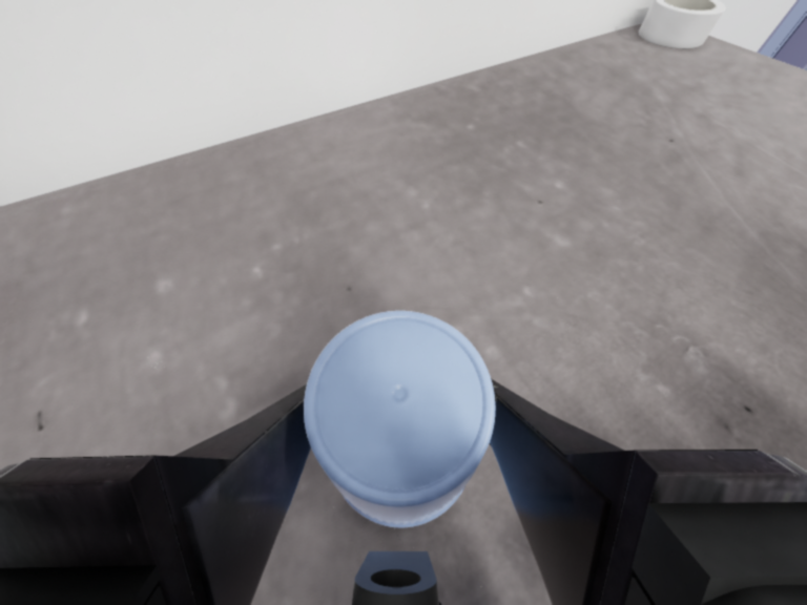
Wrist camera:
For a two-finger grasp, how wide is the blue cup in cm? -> 5.4
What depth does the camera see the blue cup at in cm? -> 9.6
